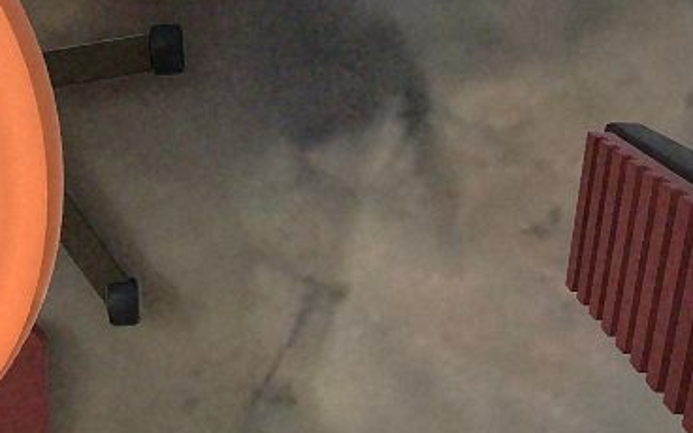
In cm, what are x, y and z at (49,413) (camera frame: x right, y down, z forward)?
(-29.8, 19.8, 87.1)

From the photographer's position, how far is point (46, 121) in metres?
0.369

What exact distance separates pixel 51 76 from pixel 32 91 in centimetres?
43.1

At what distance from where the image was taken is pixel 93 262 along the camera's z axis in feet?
2.689

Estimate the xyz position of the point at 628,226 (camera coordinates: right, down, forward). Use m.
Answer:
(0.032, 0.001, 0.102)

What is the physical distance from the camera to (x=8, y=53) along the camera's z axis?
1.164 ft

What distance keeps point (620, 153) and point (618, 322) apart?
20mm

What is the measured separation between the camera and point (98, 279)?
825mm

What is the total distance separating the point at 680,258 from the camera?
90mm

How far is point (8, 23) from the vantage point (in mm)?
353

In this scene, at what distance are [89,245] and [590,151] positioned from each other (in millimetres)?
754

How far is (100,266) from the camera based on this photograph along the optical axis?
2.696ft

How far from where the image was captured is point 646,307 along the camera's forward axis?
0.320 ft

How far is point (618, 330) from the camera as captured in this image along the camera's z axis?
104 mm

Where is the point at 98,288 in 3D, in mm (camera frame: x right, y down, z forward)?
(-237, 69, 828)
